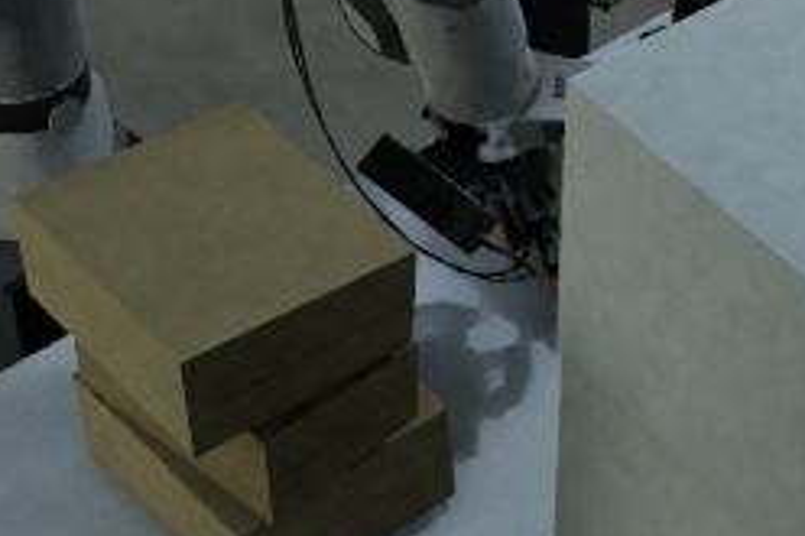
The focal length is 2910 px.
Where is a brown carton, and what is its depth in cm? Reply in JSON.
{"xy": [128, 264], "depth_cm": 204.6}
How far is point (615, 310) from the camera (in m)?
1.987
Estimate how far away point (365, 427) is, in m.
2.140
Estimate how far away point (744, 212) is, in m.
1.819
